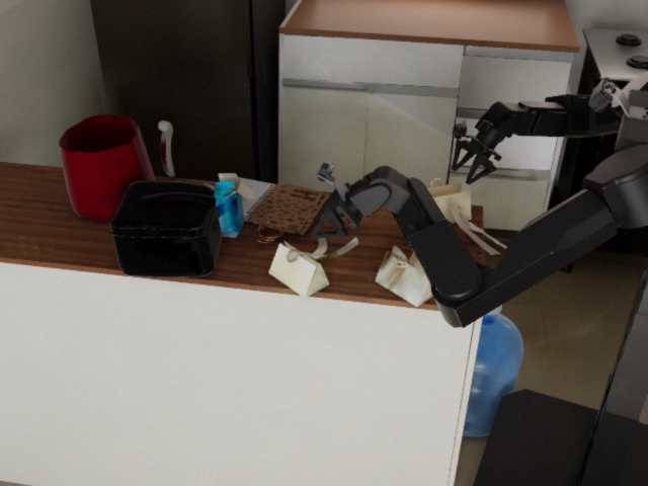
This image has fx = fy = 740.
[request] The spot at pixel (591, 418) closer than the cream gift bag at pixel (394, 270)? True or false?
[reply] false
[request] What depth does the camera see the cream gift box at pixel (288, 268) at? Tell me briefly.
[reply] Estimated at 1.69 metres.
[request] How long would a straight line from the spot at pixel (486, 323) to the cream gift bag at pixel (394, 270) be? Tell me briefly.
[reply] 0.76 metres or so.
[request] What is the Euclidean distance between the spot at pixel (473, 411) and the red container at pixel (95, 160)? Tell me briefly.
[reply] Looks like 1.41 metres.
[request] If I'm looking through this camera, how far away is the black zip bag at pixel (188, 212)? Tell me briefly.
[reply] Maybe 1.66 metres.
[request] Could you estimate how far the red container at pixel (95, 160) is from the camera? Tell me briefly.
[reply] Roughly 1.80 metres.
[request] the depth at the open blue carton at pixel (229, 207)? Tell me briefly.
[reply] Close to 1.83 metres.
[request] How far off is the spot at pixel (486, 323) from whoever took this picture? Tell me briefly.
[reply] Close to 2.31 metres.
